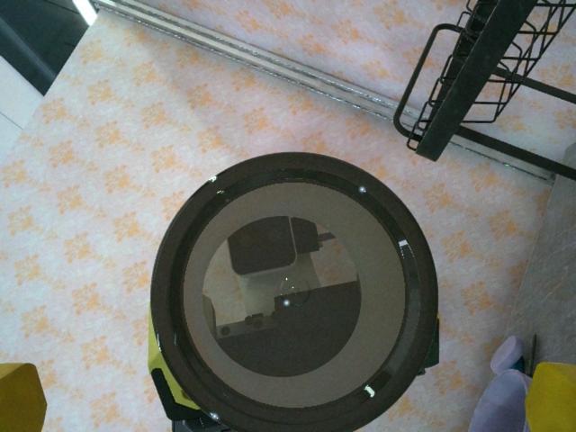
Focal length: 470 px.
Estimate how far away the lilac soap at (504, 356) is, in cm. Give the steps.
Actual span ≈ 5.8 cm
Edges: (492, 369), (522, 339)
Span in pixels = √((522 - 492)² + (369 - 339)²) = 42 px
Distance = focal length × actual span / span in pixels = 470 × 5.8 / 42 = 64.9 cm
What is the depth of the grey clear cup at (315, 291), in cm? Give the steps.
Actual span ≈ 5.9 cm
Edges: (150, 291), (438, 291)
Span in pixels = 438 - 150 = 288 px
Distance = focal length × actual span / span in pixels = 470 × 5.9 / 288 = 9.6 cm
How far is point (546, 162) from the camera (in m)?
0.394
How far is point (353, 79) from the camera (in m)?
0.874
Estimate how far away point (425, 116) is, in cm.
85.6
